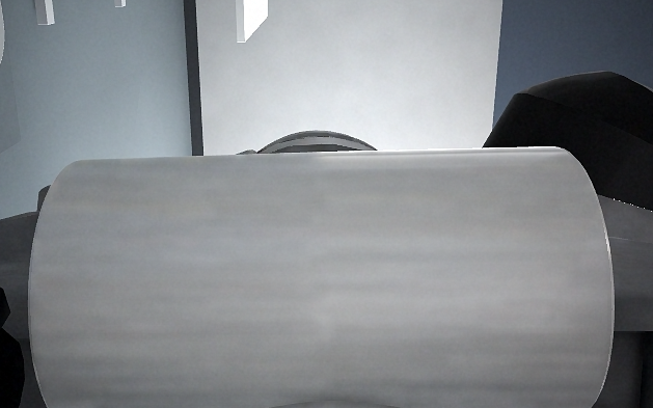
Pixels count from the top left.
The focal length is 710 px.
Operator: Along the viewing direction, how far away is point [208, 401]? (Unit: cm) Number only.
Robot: 8.0
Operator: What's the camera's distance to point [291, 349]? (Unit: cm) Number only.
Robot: 7.7
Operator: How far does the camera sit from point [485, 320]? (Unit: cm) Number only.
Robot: 7.6
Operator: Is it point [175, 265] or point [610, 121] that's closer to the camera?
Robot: point [175, 265]
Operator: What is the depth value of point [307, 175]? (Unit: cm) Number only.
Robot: 8.3
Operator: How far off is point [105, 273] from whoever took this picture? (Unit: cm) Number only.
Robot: 7.7
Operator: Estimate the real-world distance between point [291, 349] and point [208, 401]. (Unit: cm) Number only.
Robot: 1.2
